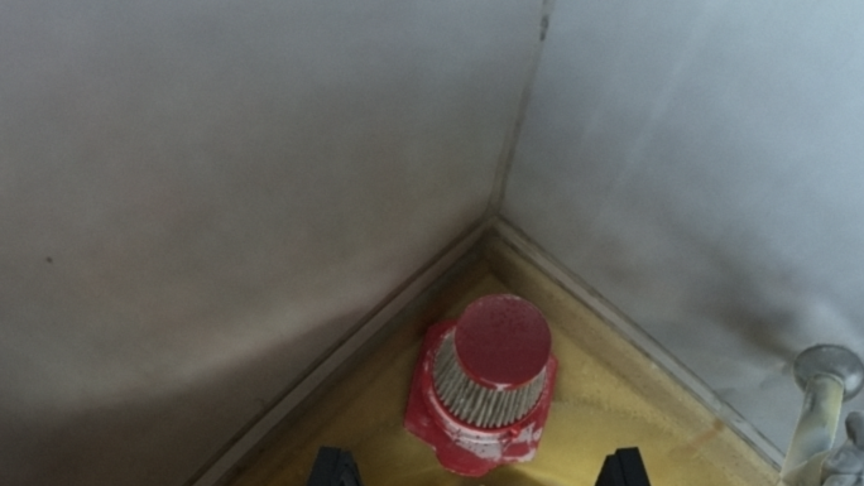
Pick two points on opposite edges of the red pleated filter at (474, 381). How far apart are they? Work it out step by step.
Real size ~ 9.8 cm
Opposite edges: (414, 370), (551, 397)
Size in the image = sqrt((551 - 414)**2 + (397 - 370)**2) = 140 px
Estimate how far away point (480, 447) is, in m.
0.25
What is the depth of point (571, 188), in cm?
22.9
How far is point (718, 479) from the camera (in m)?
0.26
